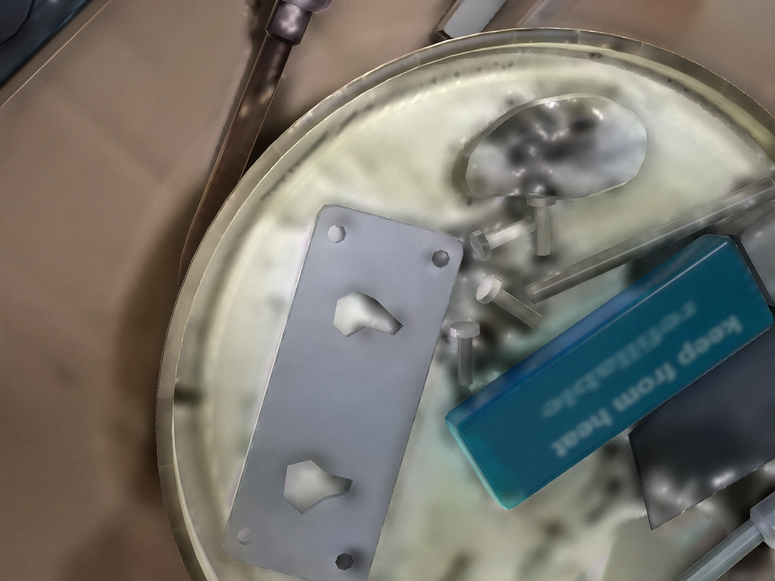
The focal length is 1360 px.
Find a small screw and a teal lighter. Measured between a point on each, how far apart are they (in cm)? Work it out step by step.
Small screw: at (492, 287), depth ≈ 26.4 cm
Teal lighter: at (522, 403), depth ≈ 26.3 cm
Difference in the image plane ≈ 2.3 cm
Depth difference = 26.4 − 26.3 = 0.1 cm
Total distance = √(difference in the image plane² + depth difference²) = √(2.3² + 0.1²) = 2.3 cm
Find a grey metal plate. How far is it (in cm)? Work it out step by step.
Location: (316, 368)
Opposite edges: (290, 575), (394, 219)
Apparent size = √((394 − 290)² + (575 − 219)²) = 371 px
Real size ≈ 7.3 cm
Distance = focal length × real size / apparent size = 1360 × 7.3 / 371 = 26.8 cm
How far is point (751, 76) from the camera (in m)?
0.278
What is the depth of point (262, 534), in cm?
26.6
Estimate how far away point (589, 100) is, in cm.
26.2
